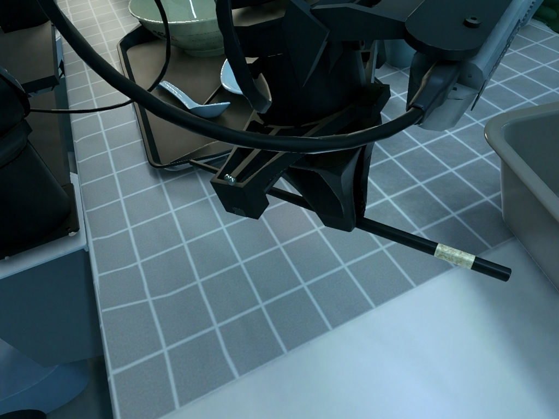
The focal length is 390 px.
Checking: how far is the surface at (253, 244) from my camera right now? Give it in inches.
approximately 14.4 in
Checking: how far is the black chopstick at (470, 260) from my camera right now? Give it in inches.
approximately 8.6 in
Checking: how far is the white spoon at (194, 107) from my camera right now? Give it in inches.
approximately 18.7 in
